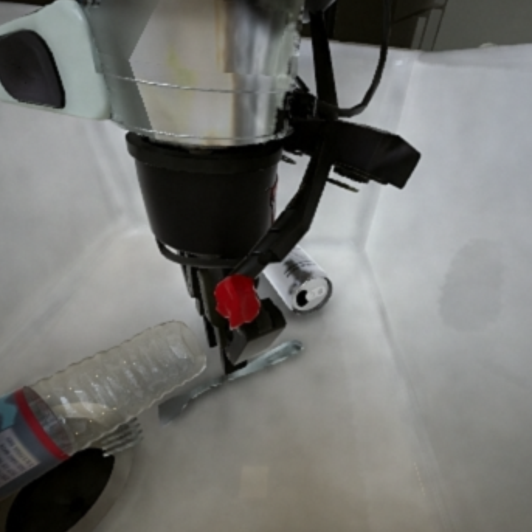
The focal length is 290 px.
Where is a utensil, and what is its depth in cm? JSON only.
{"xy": [283, 351], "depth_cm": 29.2}
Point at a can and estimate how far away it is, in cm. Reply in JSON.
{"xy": [297, 276], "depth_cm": 30.5}
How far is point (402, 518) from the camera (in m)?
0.193
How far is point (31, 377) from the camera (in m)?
0.254
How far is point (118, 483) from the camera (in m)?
0.203
